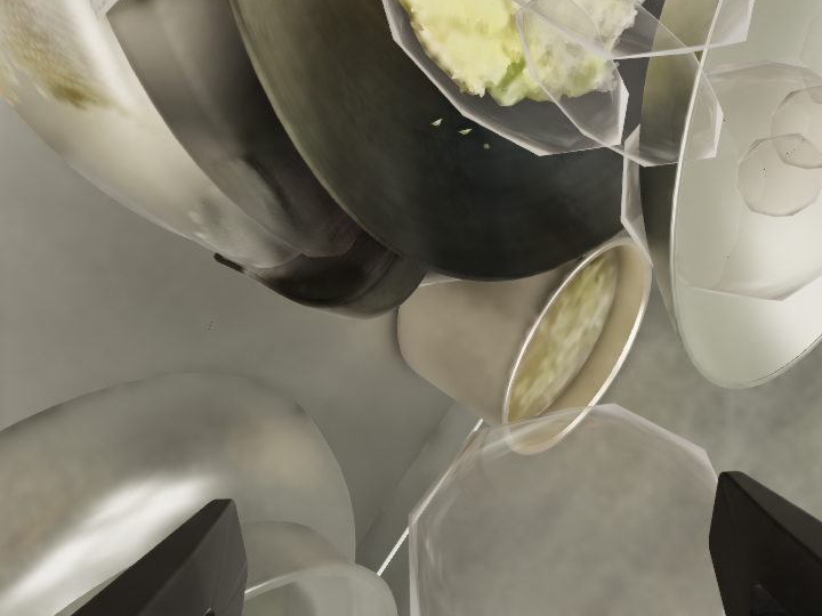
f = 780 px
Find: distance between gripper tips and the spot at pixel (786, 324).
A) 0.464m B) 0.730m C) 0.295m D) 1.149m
C
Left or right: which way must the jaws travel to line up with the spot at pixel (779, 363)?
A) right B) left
A
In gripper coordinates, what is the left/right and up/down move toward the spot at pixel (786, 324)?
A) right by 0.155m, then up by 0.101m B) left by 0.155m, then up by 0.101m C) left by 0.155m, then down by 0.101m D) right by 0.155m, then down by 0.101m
D
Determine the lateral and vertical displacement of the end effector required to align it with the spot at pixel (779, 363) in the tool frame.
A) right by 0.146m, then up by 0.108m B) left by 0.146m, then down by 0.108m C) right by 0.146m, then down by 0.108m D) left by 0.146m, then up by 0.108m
C
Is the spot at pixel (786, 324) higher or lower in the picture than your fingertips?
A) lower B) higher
B
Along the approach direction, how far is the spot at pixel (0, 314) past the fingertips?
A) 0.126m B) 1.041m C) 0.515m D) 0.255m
D
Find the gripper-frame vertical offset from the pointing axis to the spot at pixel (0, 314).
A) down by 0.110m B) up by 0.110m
A
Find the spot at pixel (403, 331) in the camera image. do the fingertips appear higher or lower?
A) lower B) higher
A
